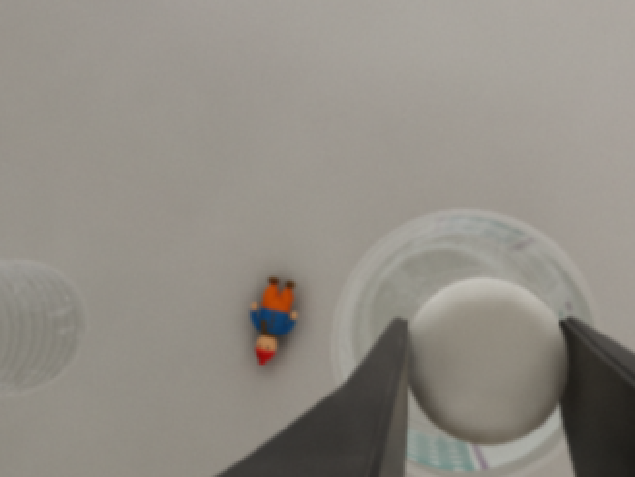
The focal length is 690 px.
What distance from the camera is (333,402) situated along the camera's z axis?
0.08 metres

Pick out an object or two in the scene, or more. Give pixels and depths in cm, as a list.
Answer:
- toy man (275,315): 34.7 cm

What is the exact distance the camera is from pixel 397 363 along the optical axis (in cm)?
9.5

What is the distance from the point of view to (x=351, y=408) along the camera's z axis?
7.7 centimetres

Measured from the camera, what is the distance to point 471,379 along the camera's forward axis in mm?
113

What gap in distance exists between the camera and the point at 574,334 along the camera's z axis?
4.26 inches
